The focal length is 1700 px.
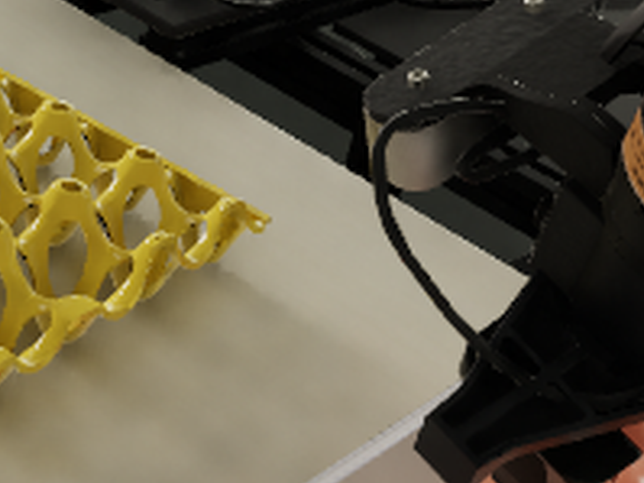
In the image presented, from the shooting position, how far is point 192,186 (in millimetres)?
724

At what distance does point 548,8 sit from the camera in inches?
19.35

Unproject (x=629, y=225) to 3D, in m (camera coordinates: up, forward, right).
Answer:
(0.004, 0.441, 0.076)

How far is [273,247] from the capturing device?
2.468ft

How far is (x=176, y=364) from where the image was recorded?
0.664 metres

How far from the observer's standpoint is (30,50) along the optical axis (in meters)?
0.859

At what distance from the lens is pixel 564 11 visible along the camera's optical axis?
489 millimetres

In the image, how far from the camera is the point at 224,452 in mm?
625

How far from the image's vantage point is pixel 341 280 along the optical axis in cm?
74.3

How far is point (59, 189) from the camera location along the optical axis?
0.659 meters

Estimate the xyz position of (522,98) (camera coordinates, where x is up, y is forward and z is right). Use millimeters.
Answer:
(37, 460, 52)
